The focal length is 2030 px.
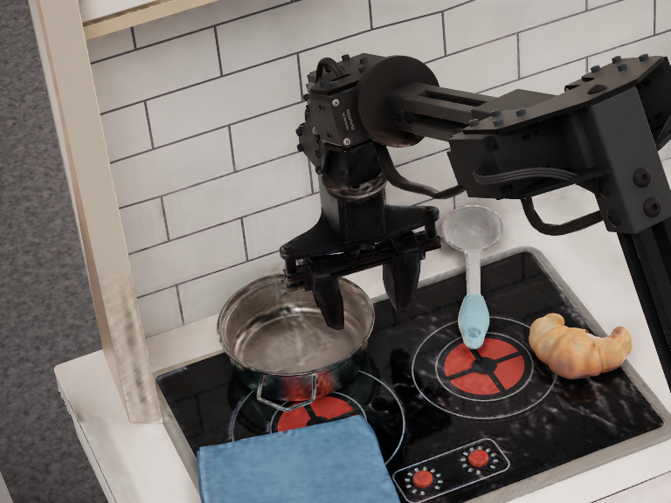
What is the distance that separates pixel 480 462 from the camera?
1212mm

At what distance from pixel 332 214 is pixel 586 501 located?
230 millimetres

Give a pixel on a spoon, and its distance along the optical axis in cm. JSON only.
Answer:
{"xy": [481, 222], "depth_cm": 137.2}

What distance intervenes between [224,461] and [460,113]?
316 millimetres

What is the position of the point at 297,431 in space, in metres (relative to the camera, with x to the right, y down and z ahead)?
(-0.023, 0.110, 1.237)

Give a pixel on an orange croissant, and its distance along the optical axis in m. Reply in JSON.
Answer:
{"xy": [584, 355], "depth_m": 1.248}

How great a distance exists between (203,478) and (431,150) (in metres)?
0.271

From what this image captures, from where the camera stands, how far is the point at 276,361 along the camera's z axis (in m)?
1.293

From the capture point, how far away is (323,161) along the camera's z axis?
3.896 ft

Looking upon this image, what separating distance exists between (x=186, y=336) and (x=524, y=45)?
0.950 ft

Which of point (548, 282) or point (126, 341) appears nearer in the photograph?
point (126, 341)

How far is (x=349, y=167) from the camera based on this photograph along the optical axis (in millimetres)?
1189

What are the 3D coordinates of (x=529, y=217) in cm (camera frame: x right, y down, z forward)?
(9.3, -1.6, 96.9)

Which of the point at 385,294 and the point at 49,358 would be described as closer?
the point at 385,294

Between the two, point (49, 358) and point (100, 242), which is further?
point (49, 358)

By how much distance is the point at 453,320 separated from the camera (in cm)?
131.0

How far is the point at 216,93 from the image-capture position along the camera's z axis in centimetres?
122.9

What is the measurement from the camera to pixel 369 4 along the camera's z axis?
123.5 cm

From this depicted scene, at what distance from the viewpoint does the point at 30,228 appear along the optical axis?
242.1cm
